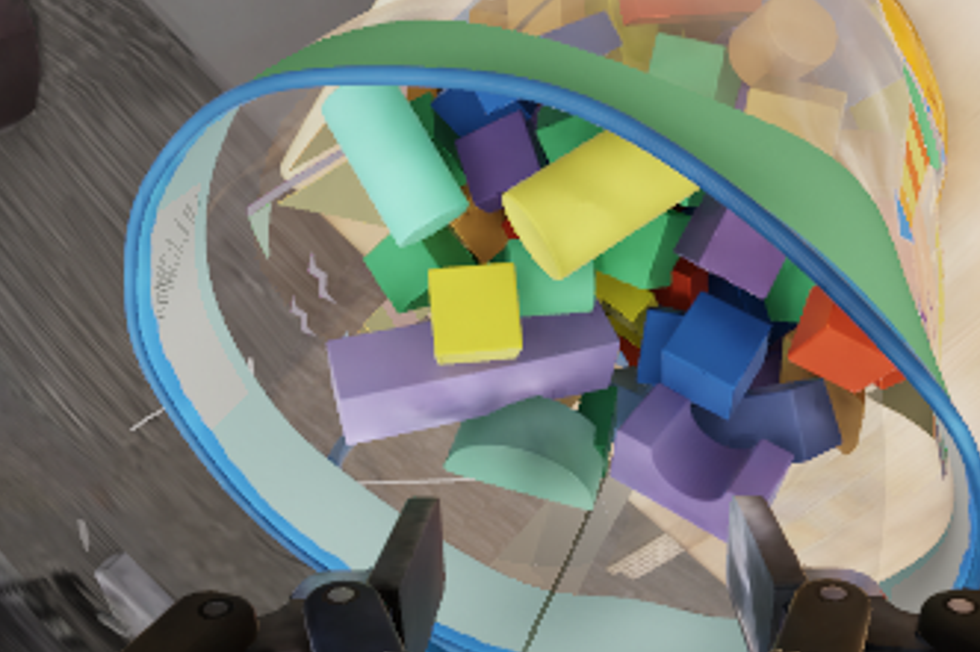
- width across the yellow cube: 0.036 meters.
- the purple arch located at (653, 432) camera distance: 0.362 meters.
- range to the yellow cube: 0.335 meters.
